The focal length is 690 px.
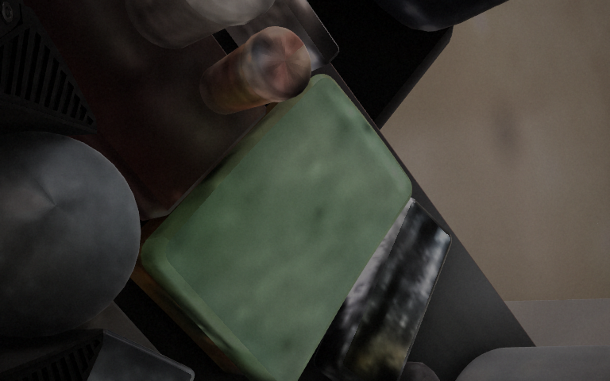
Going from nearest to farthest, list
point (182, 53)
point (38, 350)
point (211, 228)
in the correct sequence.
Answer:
1. point (38, 350)
2. point (211, 228)
3. point (182, 53)

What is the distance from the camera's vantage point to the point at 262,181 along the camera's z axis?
1.042 feet

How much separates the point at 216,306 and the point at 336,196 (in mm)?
87

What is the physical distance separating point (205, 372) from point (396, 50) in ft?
1.87

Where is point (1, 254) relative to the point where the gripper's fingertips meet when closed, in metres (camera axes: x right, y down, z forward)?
(0.000, 0.003, -0.041)

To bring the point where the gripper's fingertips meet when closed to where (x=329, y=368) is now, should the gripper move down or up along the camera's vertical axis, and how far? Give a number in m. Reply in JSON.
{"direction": "down", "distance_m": 0.081}

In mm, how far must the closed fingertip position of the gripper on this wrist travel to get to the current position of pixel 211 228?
98

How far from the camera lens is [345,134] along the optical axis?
1.161 ft

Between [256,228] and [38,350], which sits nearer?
[38,350]

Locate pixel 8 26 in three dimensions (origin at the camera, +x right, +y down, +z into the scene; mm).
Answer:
(-67, -37, 155)

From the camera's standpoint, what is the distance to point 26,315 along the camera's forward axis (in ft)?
0.56

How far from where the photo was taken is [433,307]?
44.1 cm

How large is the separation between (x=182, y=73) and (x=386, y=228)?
132 mm

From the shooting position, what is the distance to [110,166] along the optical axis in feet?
0.62

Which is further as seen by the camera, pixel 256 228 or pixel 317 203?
pixel 317 203

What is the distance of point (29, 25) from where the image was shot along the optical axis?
0.16 m

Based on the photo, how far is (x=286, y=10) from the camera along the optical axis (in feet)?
1.09

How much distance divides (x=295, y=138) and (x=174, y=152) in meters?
0.06

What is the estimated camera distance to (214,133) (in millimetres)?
322

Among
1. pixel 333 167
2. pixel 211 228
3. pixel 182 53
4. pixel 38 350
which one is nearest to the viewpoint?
pixel 38 350

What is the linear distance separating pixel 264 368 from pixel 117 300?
7.3cm

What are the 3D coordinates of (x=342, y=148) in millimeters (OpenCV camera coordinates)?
(19, -21, 351)

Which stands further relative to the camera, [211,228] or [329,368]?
[329,368]

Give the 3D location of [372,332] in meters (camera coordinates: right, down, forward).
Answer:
(0.036, 0.077, 0.374)

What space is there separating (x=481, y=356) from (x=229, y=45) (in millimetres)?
254

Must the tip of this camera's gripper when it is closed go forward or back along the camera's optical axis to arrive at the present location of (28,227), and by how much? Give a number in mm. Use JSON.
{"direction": "back", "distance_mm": 39}

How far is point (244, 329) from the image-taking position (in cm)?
30.0
